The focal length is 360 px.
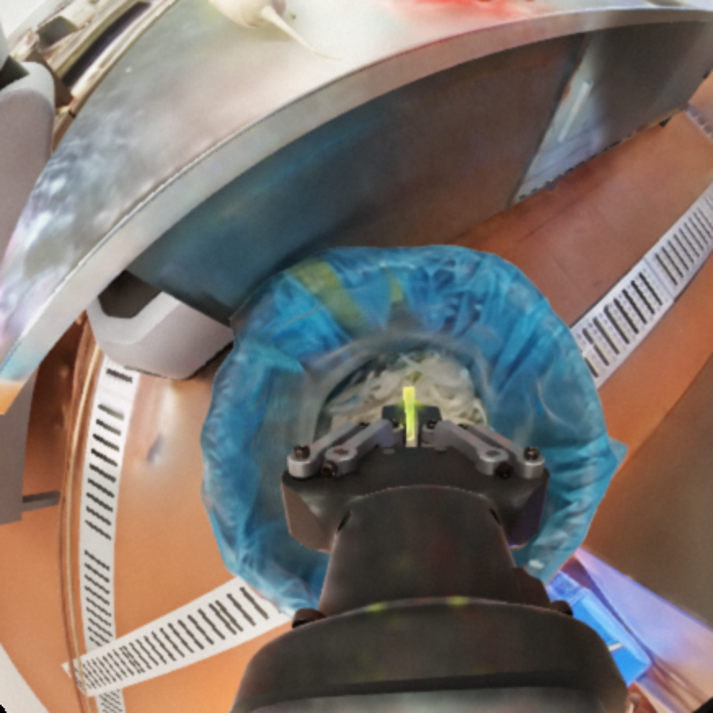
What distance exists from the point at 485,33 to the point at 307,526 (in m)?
0.410

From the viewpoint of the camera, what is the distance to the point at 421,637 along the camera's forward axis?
0.034 meters

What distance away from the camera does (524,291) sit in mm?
419

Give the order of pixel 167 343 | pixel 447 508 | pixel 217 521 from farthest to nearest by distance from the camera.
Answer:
pixel 167 343, pixel 217 521, pixel 447 508

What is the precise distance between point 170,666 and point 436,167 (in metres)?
1.681

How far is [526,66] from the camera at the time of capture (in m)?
0.340

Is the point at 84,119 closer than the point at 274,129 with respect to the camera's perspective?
No

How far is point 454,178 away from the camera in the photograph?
0.528 m

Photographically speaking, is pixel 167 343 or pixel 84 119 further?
pixel 167 343

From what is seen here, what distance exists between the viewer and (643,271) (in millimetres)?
952

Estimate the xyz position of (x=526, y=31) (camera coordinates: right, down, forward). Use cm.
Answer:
(17.0, -35.1, 24.9)

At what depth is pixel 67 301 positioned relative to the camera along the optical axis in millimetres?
241

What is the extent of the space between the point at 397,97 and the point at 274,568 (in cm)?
56.4

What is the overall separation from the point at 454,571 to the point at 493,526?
0.027 meters

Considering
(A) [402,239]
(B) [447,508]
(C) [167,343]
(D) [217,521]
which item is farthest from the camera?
(C) [167,343]

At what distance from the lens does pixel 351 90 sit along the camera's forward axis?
246mm

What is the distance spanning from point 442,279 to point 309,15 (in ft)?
1.195

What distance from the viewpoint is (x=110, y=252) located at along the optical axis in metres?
0.239

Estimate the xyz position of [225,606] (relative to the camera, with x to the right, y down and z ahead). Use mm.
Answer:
(-429, 775, 911)

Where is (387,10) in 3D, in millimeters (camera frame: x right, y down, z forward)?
(19, -340, 243)

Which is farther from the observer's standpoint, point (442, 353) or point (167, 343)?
point (167, 343)

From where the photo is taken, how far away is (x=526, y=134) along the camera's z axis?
531 mm

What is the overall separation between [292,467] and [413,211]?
0.530m
